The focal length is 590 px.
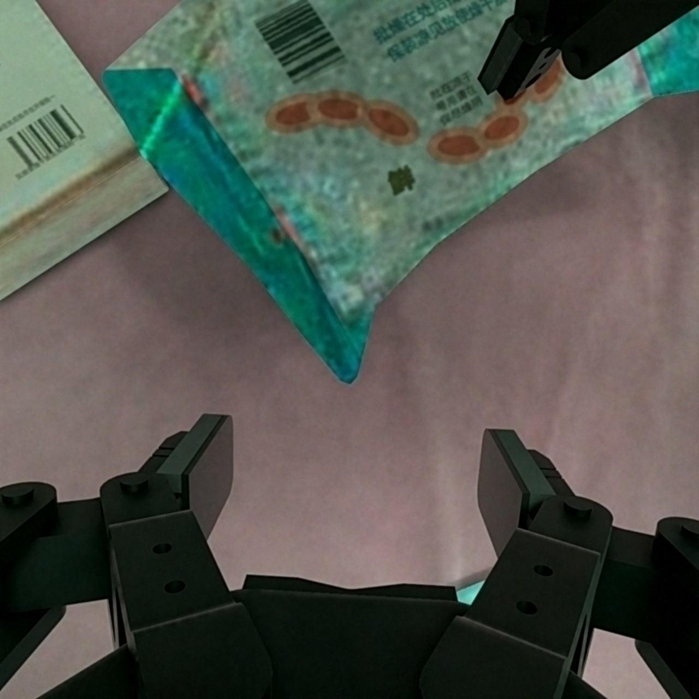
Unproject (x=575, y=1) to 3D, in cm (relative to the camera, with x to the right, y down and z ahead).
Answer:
(6.1, -9.4, 16.0)

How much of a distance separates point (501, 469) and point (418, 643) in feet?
0.207

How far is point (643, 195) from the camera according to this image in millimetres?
306

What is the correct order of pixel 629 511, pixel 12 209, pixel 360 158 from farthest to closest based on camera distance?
pixel 629 511
pixel 12 209
pixel 360 158

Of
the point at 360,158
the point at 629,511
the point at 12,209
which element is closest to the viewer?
the point at 360,158

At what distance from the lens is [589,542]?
97mm

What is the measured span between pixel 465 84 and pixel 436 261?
0.105m

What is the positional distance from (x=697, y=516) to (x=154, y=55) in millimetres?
309

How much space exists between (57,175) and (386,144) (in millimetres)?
147

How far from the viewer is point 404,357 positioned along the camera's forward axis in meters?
0.288

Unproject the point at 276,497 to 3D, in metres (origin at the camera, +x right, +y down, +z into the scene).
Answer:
(-0.034, 0.069, 0.274)

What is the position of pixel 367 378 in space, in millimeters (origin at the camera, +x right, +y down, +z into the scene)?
(9, 14, 285)

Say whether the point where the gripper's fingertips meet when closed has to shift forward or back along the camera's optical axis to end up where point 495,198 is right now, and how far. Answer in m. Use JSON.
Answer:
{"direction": "forward", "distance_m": 0.061}

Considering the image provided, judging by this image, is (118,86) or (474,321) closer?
(118,86)

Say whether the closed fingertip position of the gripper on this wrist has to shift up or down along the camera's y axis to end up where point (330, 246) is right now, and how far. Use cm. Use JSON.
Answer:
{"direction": "up", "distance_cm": 6.5}

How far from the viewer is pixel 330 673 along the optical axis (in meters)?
0.069

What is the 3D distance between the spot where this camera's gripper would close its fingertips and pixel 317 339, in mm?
69

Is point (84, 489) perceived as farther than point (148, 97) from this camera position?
Yes

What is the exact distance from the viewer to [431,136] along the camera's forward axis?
20.6 cm

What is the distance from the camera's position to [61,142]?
258 millimetres

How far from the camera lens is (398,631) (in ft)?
0.251

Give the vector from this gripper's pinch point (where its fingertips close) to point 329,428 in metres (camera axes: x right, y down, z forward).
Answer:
(-0.011, 0.010, 0.127)

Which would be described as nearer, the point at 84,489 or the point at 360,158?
the point at 360,158

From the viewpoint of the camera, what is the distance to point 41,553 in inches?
3.97

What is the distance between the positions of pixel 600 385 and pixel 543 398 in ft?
0.097

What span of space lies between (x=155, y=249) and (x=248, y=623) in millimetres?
256

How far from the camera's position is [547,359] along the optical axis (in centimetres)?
29.0
